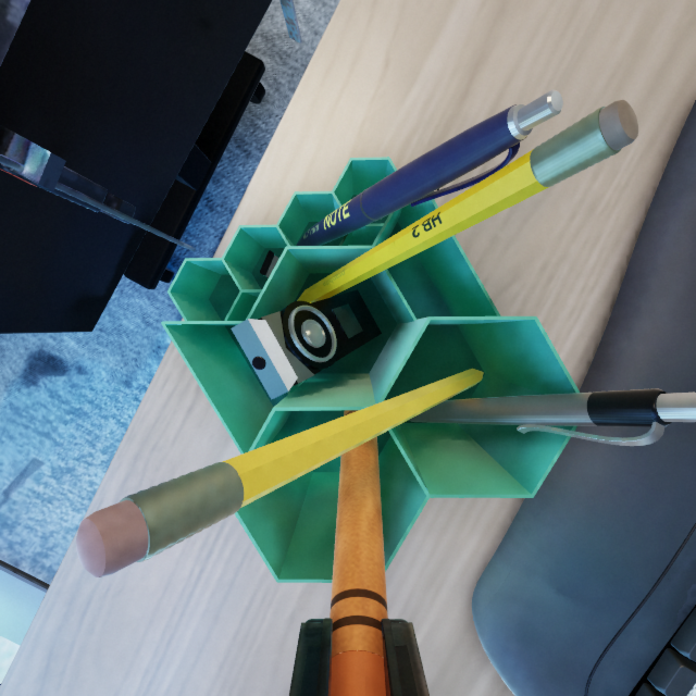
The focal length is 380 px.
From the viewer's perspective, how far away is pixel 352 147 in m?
0.189

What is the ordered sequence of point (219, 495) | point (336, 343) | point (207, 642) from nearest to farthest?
point (219, 495) → point (336, 343) → point (207, 642)

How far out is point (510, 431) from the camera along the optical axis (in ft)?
0.455

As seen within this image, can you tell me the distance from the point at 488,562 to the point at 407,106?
233mm

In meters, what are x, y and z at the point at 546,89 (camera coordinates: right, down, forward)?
(0.097, -0.126, 0.185)

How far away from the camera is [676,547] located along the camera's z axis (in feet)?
0.542

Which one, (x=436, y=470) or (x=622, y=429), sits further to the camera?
(x=622, y=429)

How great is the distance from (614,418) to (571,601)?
136 millimetres

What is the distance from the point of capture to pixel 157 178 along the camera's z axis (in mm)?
416

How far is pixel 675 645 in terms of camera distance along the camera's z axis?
164mm

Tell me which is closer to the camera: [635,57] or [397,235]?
[397,235]

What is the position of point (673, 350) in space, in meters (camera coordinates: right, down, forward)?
(0.144, 0.001, 0.168)

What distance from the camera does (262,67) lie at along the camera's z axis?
815 millimetres

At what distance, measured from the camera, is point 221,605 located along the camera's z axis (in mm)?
203

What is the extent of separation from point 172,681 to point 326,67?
329 millimetres

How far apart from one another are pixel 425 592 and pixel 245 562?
97 mm

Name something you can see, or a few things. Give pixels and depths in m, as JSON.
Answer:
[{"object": "yellow pencil", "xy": [208, 504], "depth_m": 0.050}]

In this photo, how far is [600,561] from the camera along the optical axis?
17.2cm
